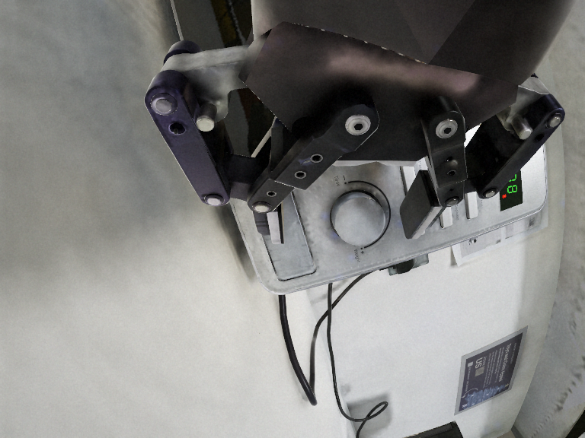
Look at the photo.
Any idea how far the black power cable near 283,320 is from the power cord near 343,413 (millimeters)? -> 409
distance camera the black power cable near 283,320
I need it in millimeters. -> 272
Determine whether the power cord near 343,413 is positioned at a distance of less than 1200 millimetres from the camera. Return a boolean. -> true
